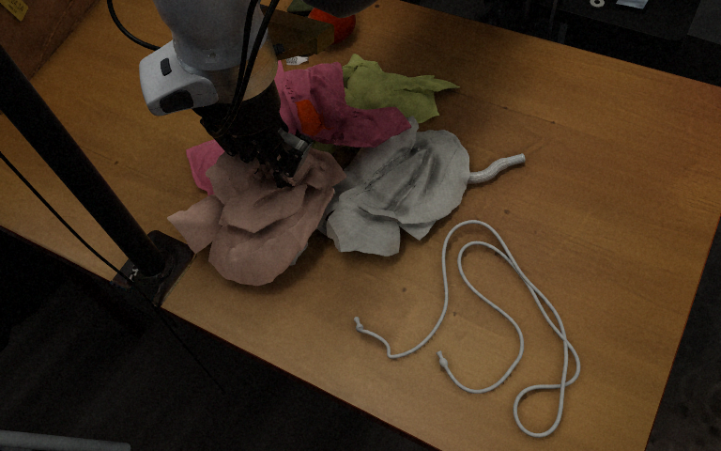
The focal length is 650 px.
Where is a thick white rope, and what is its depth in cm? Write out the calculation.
Pixel: (512, 161)
Opposite edges: (467, 182), (523, 155)
Apparent size = √((523 − 467)² + (182 − 155)²) = 62 px
Actual size ≈ 8.0 cm
Depth = focal length × actual size / apparent size = 650 × 8.0 / 62 = 83.9 cm
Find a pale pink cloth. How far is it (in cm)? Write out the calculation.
Pixel: (237, 225)
Opposite edges: (215, 163), (306, 240)
Apparent size = √((306 − 215)² + (240 − 163)²) = 119 px
Actual size ≈ 14.4 cm
Depth = focal length × actual size / apparent size = 650 × 14.4 / 119 = 78.7 cm
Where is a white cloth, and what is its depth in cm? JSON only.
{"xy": [390, 186], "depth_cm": 78.8}
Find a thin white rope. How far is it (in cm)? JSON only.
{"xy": [574, 379], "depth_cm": 67.4}
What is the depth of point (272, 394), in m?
1.609
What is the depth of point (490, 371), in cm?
69.3
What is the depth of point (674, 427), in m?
1.463
